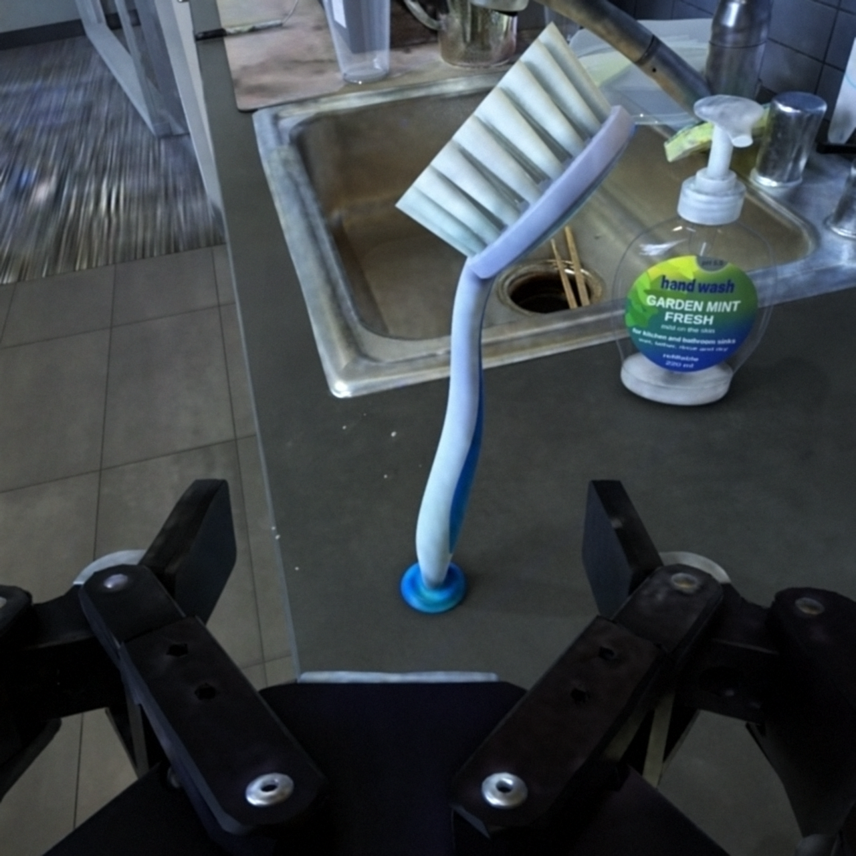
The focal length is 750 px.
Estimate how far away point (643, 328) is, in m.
0.420
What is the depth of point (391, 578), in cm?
37.1
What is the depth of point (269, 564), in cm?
146.7
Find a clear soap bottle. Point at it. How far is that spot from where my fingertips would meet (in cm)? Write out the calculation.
Where the fingertips would meet: at (408, 495), depth: about 18.3 cm
Clear soap bottle: at (701, 272), depth: about 38.9 cm
Ahead = object depth - fingertip depth = 38.9 - 18.3 = 20.6 cm
Right of the fingertips: about 14.6 cm
Down from the fingertips: about -9.7 cm
Distance = sqrt(ahead^2 + right^2 + down^2) = sqrt(20.6^2 + 14.6^2 + (-9.7)^2) = 27.0 cm
